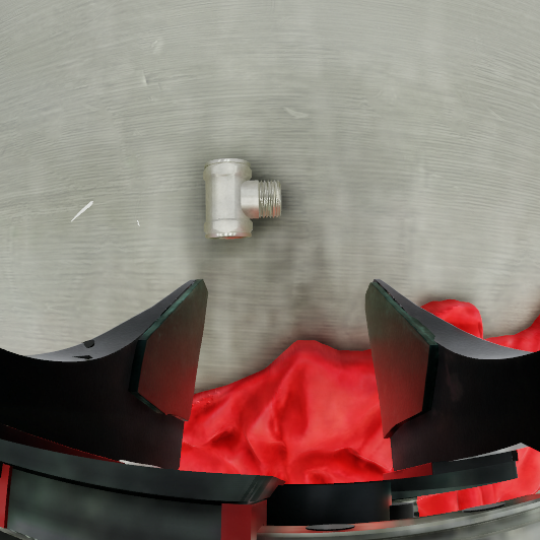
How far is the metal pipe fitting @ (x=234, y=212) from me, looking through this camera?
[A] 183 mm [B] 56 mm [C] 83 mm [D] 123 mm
A
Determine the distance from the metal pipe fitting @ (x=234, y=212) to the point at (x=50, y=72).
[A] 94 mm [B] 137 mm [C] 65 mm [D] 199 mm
D
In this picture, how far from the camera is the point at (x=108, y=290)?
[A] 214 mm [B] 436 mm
A
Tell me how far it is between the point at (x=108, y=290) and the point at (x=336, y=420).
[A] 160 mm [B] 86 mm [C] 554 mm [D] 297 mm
A
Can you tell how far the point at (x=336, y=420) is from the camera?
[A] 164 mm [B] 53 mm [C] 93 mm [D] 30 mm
A
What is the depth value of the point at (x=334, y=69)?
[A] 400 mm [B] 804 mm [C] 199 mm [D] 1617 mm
C
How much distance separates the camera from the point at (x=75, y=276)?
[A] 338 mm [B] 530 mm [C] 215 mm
C
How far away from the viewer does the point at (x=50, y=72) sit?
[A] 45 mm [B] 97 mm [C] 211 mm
C
